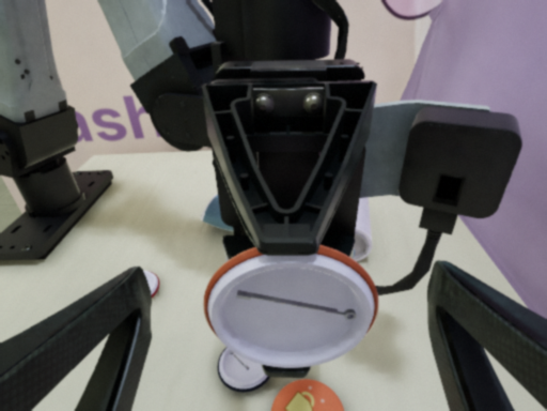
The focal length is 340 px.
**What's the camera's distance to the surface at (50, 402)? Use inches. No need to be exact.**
10 in

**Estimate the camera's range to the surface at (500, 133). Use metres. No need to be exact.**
0.13 m

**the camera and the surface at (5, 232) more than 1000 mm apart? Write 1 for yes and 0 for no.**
0

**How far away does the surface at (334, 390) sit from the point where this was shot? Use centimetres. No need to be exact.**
25 cm

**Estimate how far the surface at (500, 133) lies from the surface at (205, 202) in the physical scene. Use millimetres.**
391 mm

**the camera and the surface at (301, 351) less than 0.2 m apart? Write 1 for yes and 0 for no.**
1

